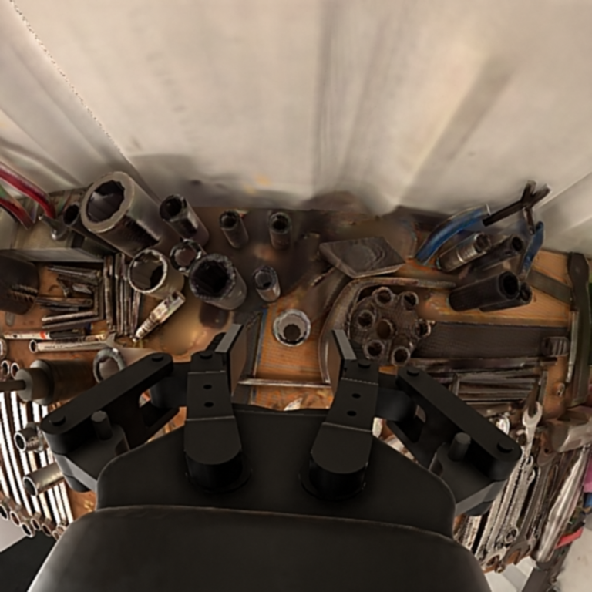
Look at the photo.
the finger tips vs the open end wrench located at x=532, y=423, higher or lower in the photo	higher
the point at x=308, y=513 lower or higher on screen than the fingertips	lower
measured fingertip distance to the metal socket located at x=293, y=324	6.8cm
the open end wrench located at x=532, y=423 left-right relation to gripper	right
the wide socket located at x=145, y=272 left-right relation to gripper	left
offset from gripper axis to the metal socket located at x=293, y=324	0.3cm to the right; 1.1cm down
